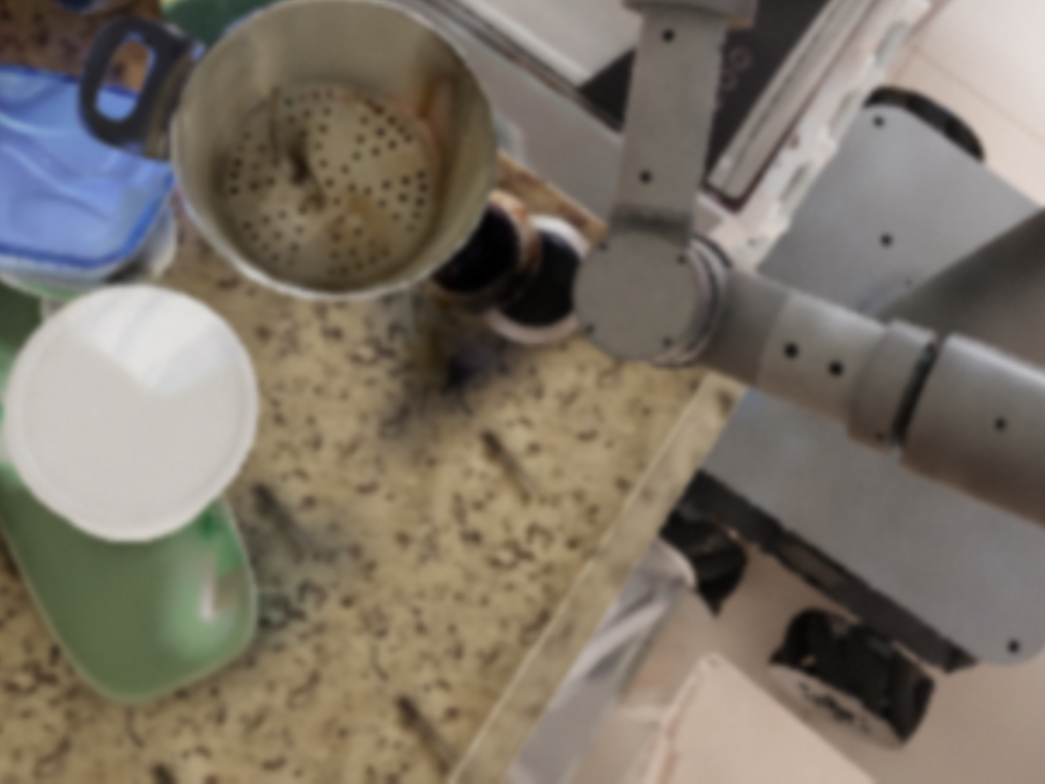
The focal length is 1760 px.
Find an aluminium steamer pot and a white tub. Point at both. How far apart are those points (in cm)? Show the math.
Aluminium steamer pot: at (383, 39), depth ≈ 104.9 cm
White tub: at (140, 397), depth ≈ 91.1 cm
Offset across the image ≈ 22.5 cm
Depth offset = 104.9 - 91.1 = 13.8 cm
Straight-line distance = sqrt(offset across the image^2 + depth offset^2) = sqrt(22.5^2 + 13.8^2) = 26.4 cm
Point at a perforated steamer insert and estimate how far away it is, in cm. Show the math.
Position in the image: (321, 206)
Edge pixels: (215, 185), (436, 185)
Apparent span = 436 - 215 = 221 px
True span ≈ 13.2 cm
Distance = focal length * true span / apparent span = 1760 * 13.2 / 221 = 105.1 cm
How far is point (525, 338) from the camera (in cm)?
114.9
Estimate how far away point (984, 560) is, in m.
1.894
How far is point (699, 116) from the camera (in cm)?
76.9
